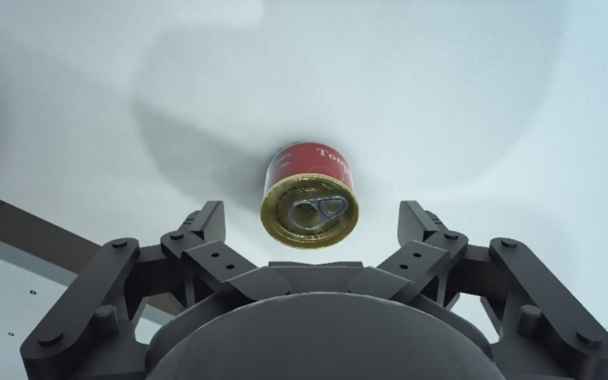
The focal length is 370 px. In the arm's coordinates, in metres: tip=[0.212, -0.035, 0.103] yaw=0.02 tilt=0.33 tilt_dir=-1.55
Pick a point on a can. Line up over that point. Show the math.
Can: pixel (302, 194)
Where the gripper would land: (311, 203)
Gap right in the image ≈ -0.005 m
Gap up in the image ≈ 0.004 m
Image right, in the arm's axes = (cos(yaw), sin(yaw)) = (cos(0.02), sin(0.02)) = (1.000, 0.020)
Image up, in the arm's axes = (-sin(yaw), cos(yaw)) = (-0.020, 1.000)
Move = gap right × image right + gap up × image up = -0.005 × (1.000, 0.020) + 0.004 × (-0.020, 1.000) = (-0.005, 0.004) m
Goal = tip + move = (0.212, -0.035) + (-0.005, 0.004) = (0.207, -0.031) m
Length of the move = √((-0.005)² + 0.004²) = 0.006 m
Lined up before the move (within 0.02 m)? 0.006 < 0.02, so yes
